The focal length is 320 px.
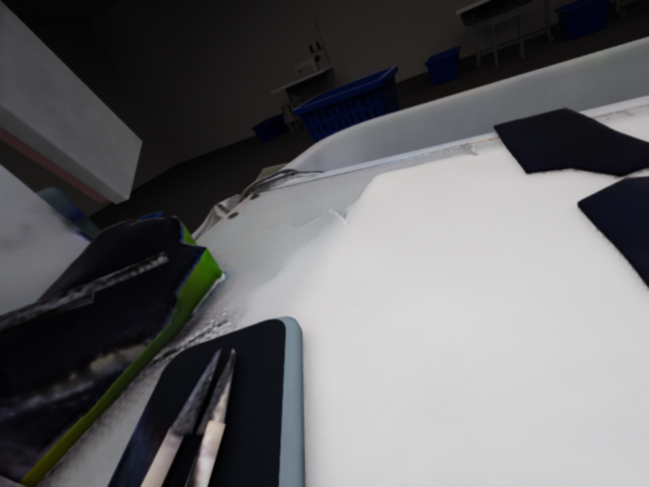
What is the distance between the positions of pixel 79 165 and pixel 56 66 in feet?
0.067

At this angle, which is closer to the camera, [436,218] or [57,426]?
[57,426]

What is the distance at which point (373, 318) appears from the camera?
0.481 feet

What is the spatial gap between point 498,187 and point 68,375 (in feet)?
0.847

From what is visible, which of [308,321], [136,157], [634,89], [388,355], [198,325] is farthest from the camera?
[634,89]

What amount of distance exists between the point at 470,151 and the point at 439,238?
4.84 inches

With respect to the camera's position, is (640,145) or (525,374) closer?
(525,374)

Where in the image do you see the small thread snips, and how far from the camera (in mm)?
[213, 425], 106 mm

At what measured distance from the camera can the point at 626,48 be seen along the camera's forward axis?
42.4cm

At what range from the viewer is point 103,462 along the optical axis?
13.5cm

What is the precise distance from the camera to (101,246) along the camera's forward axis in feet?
0.727

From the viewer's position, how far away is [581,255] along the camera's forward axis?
5.19 inches

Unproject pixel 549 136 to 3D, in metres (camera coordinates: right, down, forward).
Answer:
(0.158, -0.075, 0.222)

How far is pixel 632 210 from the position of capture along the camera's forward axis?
0.137m

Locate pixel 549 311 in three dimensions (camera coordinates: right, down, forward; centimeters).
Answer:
(8.3, 2.5, 11.6)

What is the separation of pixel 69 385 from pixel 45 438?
22mm

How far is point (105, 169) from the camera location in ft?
0.218

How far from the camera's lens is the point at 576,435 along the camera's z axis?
0.084m
